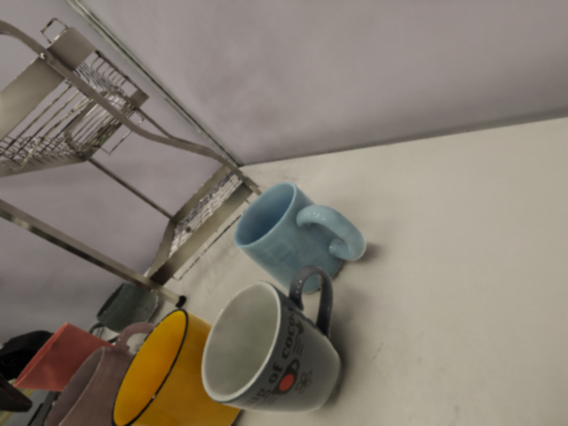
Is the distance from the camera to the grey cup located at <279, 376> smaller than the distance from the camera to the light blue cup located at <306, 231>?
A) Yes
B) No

A) Yes

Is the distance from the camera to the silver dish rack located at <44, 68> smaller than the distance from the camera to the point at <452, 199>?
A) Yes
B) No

B) No

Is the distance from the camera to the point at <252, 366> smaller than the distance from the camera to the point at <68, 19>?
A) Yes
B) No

A) Yes

